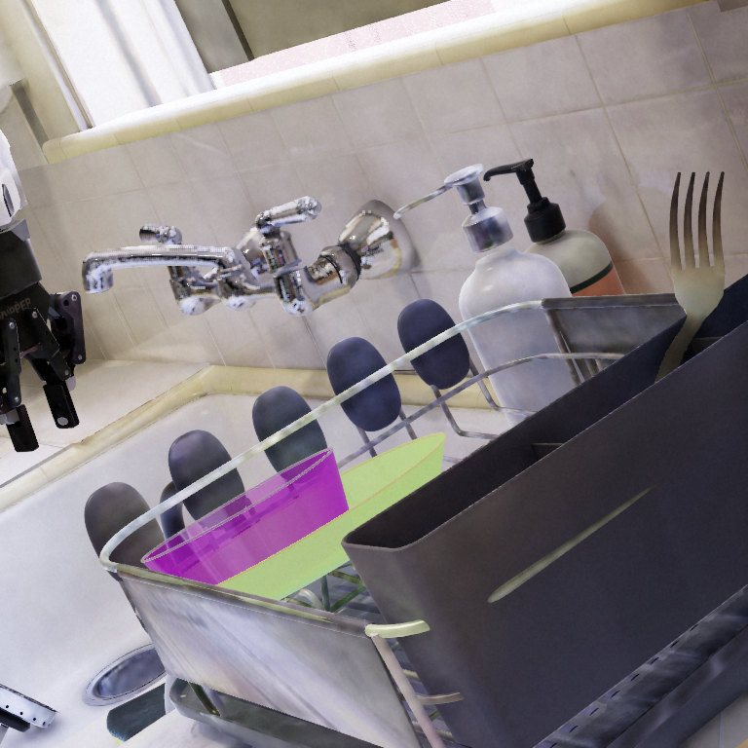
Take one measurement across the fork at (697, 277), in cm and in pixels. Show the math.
True size: about 2.4 cm
Endpoints: (672, 275), (724, 280)
Size in the image = sqrt((724 - 672)^2 + (280 - 275)^2) = 52 px
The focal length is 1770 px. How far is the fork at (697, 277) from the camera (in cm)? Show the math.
Distance = focal length * true size / size in the image = 1770 * 2.4 / 52 = 81.7 cm
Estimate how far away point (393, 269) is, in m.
1.430
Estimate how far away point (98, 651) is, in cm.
177.4
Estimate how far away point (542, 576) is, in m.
0.709
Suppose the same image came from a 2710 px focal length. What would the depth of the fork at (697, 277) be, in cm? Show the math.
Distance = focal length * true size / size in the image = 2710 * 2.4 / 52 = 125.1 cm
